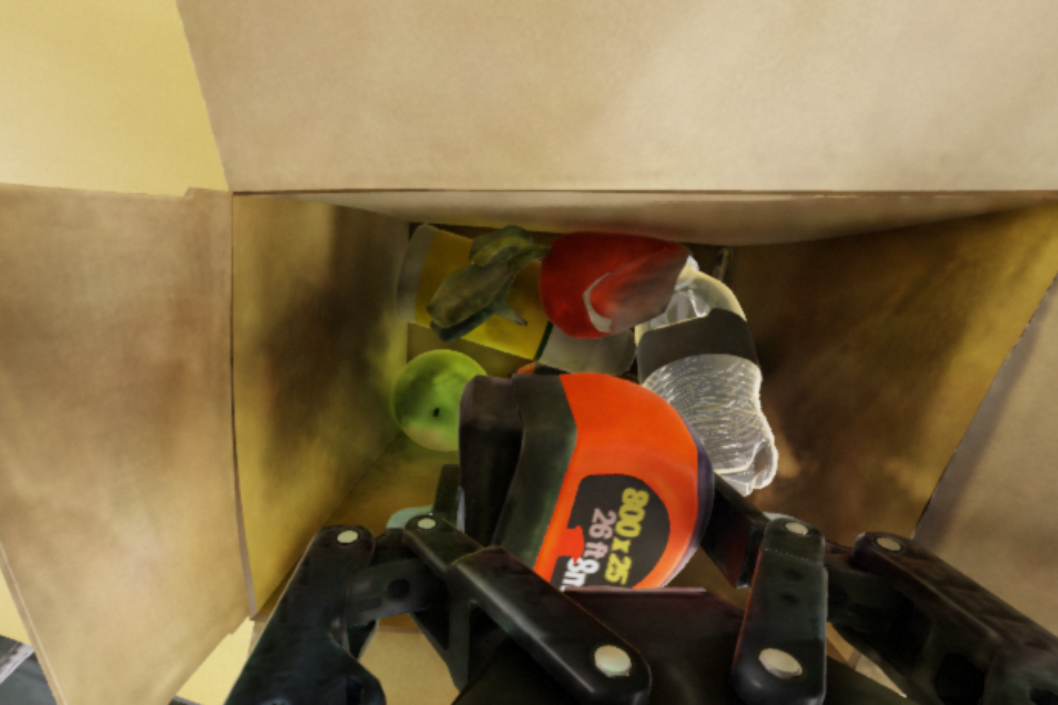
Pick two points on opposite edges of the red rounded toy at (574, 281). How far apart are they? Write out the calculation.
True size ≈ 13.8 cm
Edge pixels: (440, 285), (677, 278)
Size in the image = √((677 - 440)² + (285 - 278)²) = 237 px
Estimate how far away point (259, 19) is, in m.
0.11
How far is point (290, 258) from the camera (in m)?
0.18
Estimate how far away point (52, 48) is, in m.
0.34
